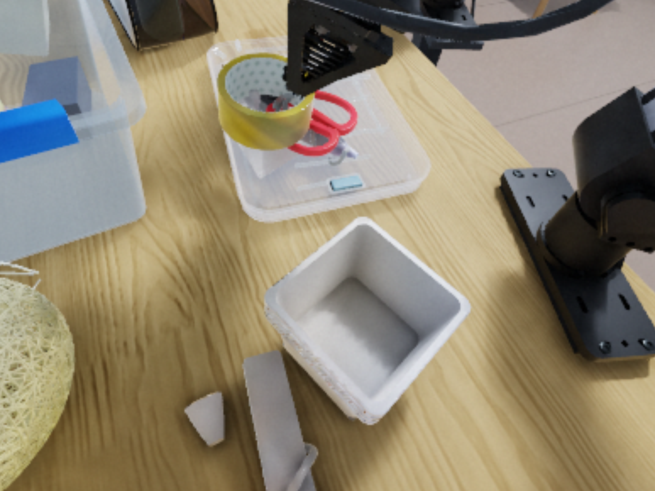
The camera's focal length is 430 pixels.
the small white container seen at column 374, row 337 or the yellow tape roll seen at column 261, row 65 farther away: yellow tape roll
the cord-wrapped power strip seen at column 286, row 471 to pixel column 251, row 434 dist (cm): 5
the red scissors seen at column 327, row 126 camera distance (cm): 43
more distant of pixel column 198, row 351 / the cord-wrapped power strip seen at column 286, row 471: pixel column 198, row 351
